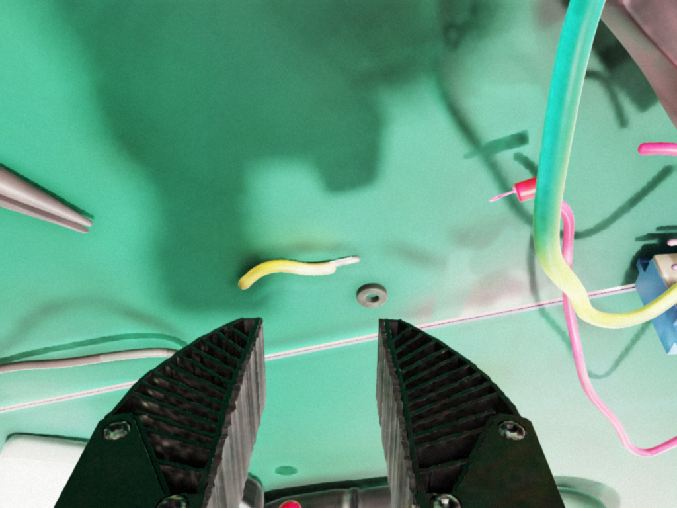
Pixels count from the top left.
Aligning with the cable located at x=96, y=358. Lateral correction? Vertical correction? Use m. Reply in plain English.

0.131 meters left and 0.090 meters down, roughly.

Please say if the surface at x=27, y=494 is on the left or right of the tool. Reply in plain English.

I'd say left.

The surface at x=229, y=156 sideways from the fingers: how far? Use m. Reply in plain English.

Probably 0.042 meters left.

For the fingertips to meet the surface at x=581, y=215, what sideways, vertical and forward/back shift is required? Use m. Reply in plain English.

0.118 meters right, 0.001 meters up and 0.116 meters forward, relative to the hand.

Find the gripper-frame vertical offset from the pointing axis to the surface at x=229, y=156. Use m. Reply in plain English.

The up/down offset of the surface at x=229, y=156 from the tool axis, in the gripper frame, is 0.032 meters up.

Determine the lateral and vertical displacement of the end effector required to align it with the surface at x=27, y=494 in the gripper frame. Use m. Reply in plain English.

The alignment correction needed for the surface at x=27, y=494 in the gripper's own frame is 0.229 meters left and 0.246 meters down.

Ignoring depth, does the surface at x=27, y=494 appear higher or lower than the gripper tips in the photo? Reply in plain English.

In the photo, the surface at x=27, y=494 appears lower than the gripper tips.

